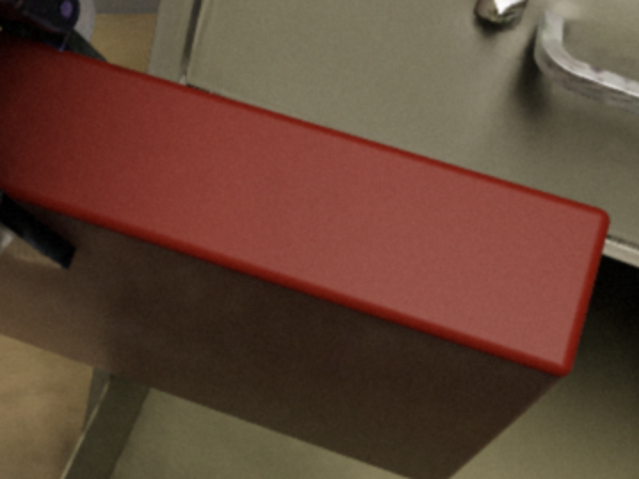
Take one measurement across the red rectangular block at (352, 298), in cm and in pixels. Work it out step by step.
True span: about 13.3 cm
Opposite edges: (7, 196), (573, 364)
Apparent span = sqrt((573 - 7)^2 + (364 - 196)^2) = 590 px
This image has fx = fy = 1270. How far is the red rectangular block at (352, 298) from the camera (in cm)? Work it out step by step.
Distance = focal length * true span / apparent span = 1270 * 13.3 / 590 = 28.6 cm
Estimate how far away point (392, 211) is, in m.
0.29
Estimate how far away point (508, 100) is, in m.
0.50
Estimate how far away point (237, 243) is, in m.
0.29
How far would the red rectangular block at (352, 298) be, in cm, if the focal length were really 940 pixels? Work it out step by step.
Distance = focal length * true span / apparent span = 940 * 13.3 / 590 = 21.2 cm
